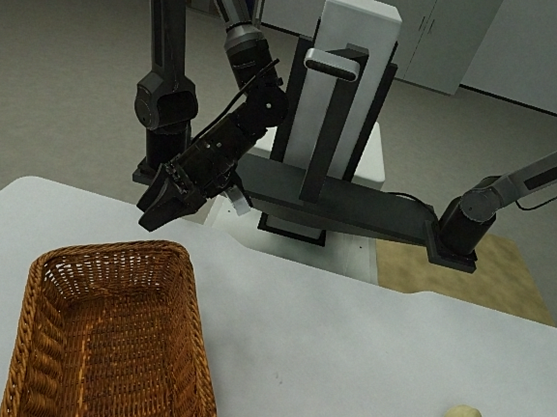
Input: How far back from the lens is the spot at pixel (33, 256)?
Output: 24.9 inches
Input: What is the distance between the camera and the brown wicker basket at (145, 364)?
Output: 20.4 inches
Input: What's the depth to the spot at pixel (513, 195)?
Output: 25.5 inches
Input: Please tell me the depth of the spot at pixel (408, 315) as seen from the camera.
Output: 27.6 inches
